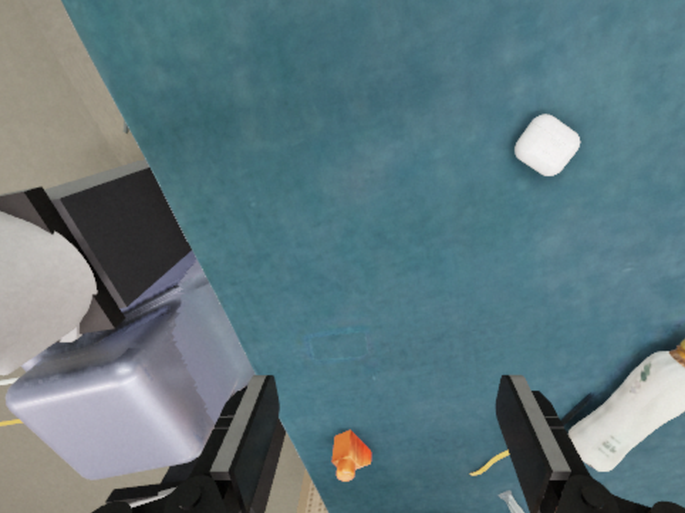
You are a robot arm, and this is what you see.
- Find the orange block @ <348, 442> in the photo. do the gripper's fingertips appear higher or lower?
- The gripper's fingertips are higher in the photo.
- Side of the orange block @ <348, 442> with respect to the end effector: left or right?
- The answer is left.
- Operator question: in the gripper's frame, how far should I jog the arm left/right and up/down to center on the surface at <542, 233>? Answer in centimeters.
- Shift 17.7 cm to the right and 4.0 cm down.
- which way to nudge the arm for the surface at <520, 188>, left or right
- Hmm, right.
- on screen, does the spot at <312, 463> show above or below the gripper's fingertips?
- In the photo, the spot at <312, 463> is below the gripper's fingertips.
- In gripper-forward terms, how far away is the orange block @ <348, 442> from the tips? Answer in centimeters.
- About 22.5 cm.
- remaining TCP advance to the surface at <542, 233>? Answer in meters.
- The surface at <542, 233> is 0.249 m ahead.
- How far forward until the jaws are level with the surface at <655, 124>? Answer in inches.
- Approximately 9.8 in.
